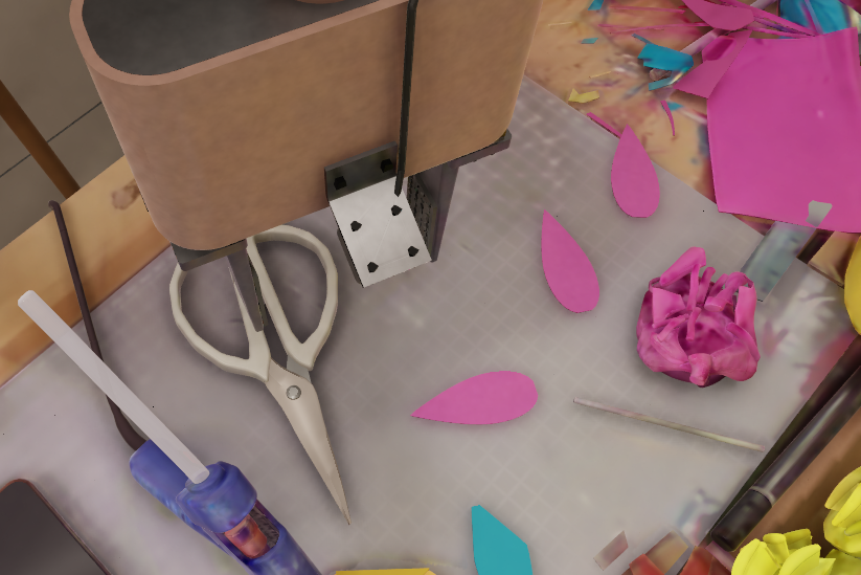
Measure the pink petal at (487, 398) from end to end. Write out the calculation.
Real size ≈ 6.4 cm
Edges: (411, 414), (535, 389)
Size in the image = √((535 − 411)² + (414 − 389)²) = 126 px
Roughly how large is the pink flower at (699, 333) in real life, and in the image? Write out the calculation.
Real size ≈ 5.4 cm
Edges: (684, 381), (718, 277)
Size in the image = √((718 − 684)² + (381 − 277)²) = 109 px
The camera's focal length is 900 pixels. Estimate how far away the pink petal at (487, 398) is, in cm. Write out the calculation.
Distance = focal length × real size / size in the image = 900 × 6.4 / 126 = 45.7 cm
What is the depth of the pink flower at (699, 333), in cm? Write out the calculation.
Distance = focal length × real size / size in the image = 900 × 5.4 / 109 = 44.6 cm
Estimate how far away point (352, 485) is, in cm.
43.3
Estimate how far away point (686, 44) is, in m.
0.564
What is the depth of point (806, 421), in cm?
44.7
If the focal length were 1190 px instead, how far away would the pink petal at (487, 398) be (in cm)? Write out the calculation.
Distance = focal length × real size / size in the image = 1190 × 6.4 / 126 = 60.4 cm
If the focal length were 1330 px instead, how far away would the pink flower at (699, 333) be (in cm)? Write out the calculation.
Distance = focal length × real size / size in the image = 1330 × 5.4 / 109 = 65.9 cm
